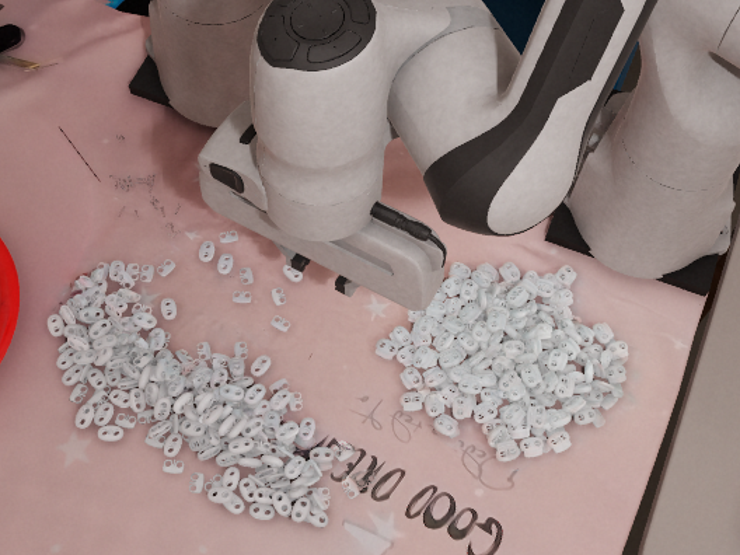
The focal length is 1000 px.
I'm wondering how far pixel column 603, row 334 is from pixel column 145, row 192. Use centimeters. 47.6 cm
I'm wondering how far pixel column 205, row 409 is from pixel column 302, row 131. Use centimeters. 37.5 cm
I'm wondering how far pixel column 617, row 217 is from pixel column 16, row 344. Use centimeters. 57.3 cm
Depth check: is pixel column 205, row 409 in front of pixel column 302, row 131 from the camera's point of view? No
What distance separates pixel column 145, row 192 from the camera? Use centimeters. 102.0 cm
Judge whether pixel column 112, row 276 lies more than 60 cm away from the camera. Yes
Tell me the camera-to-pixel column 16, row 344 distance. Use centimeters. 94.4 cm
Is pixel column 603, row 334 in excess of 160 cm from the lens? No
